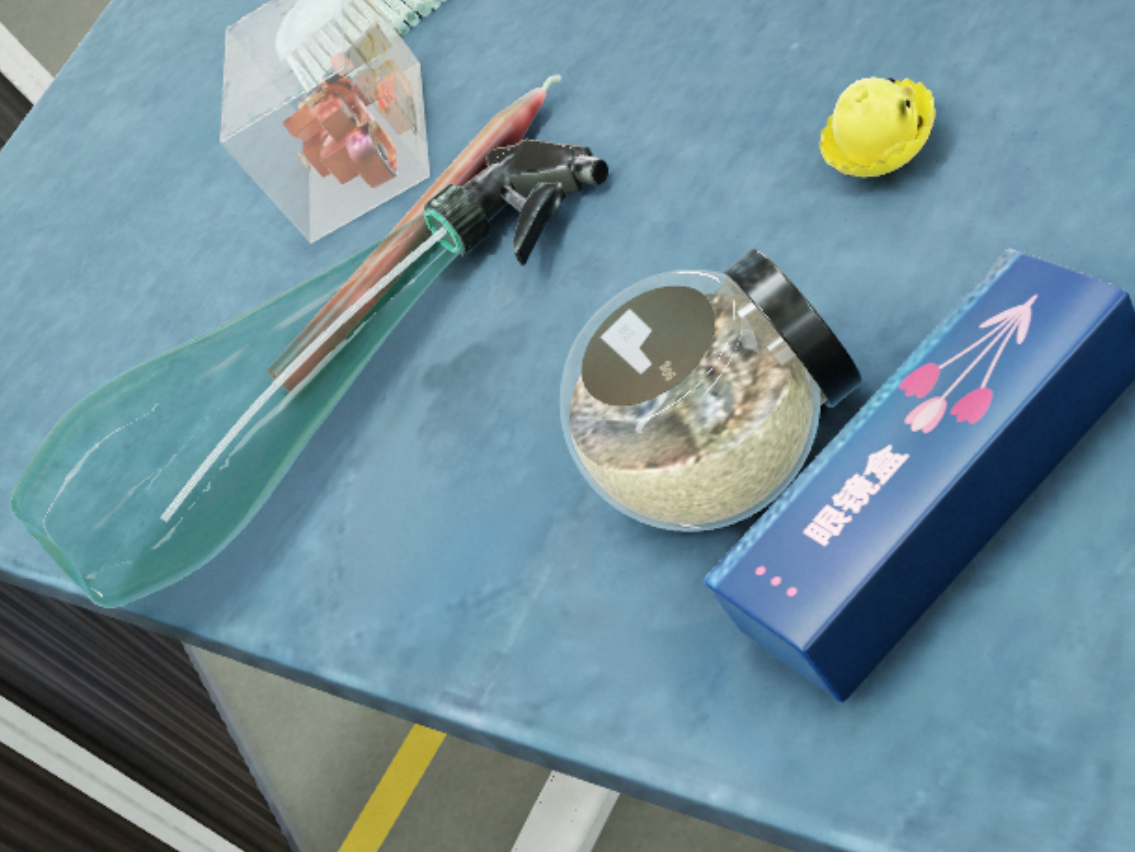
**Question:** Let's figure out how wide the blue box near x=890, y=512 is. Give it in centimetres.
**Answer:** 6.2 centimetres

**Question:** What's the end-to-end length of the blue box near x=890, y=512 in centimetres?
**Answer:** 16.5 centimetres

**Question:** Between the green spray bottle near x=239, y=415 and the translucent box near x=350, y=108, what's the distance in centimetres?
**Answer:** 19.6 centimetres

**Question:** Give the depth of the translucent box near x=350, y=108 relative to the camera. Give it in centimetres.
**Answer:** 80.6 centimetres

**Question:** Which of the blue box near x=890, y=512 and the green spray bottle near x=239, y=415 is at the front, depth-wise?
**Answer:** The blue box

